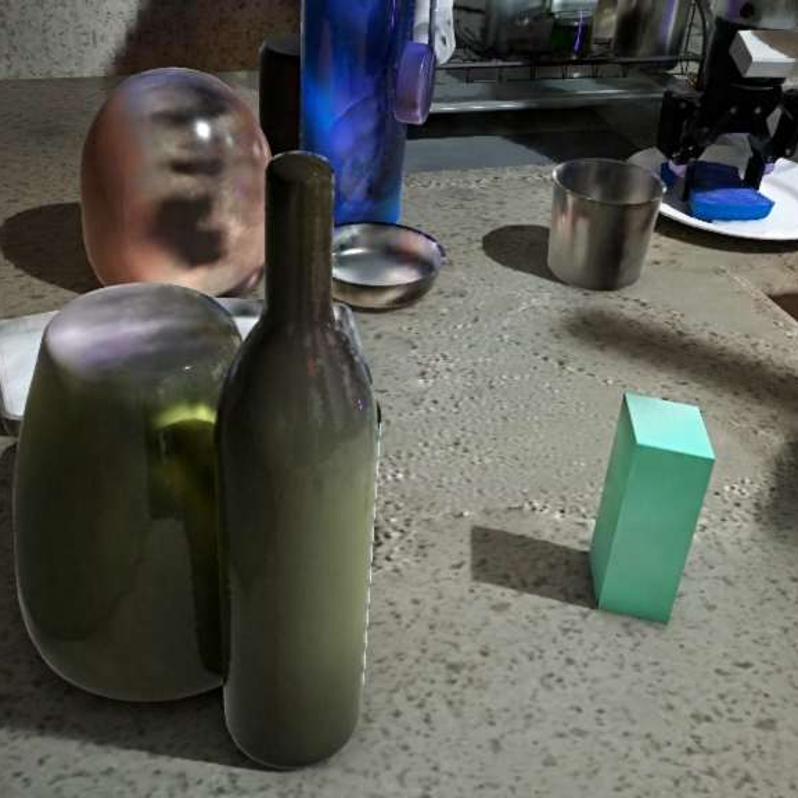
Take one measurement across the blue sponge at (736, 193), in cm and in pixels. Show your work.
Actual span ≈ 7.7 cm
Edge pixels: (691, 187), (771, 199)
Span in pixels = √((771 - 691)² + (199 - 187)²) = 81 px
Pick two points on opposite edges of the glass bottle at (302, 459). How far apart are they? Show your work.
Actual span ≈ 6.3 cm
Edge pixels: (215, 459), (378, 459)
Span in pixels = 378 - 215 = 163 px
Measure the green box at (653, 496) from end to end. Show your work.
Actual span ≈ 12.2 cm
Edge pixels: (627, 615), (674, 403)
Span in pixels = √((674 - 627)² + (615 - 403)²) = 217 px
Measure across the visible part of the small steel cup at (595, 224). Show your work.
Actual span ≈ 8.4 cm
Edge pixels: (550, 221), (653, 228)
Span in pixels = √((653 - 550)² + (228 - 221)²) = 103 px
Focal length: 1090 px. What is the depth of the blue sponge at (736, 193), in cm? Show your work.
Distance from the camera = focal length · actual span / span in pixels = 1090 · 7.7 / 81 = 103.6 cm
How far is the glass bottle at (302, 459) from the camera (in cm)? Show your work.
Distance from the camera = focal length · actual span / span in pixels = 1090 · 6.3 / 163 = 42.1 cm
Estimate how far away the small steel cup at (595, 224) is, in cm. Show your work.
Distance from the camera = focal length · actual span / span in pixels = 1090 · 8.4 / 103 = 88.9 cm
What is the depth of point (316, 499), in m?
0.410
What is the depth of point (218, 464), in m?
0.421
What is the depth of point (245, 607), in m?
0.447
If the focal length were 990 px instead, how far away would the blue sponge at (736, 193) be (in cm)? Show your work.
Distance from the camera = focal length · actual span / span in pixels = 990 · 7.7 / 81 = 94.1 cm
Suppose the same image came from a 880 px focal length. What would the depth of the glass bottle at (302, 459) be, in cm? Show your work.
Distance from the camera = focal length · actual span / span in pixels = 880 · 6.3 / 163 = 34.0 cm
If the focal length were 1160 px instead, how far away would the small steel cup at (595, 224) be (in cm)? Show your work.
Distance from the camera = focal length · actual span / span in pixels = 1160 · 8.4 / 103 = 94.6 cm
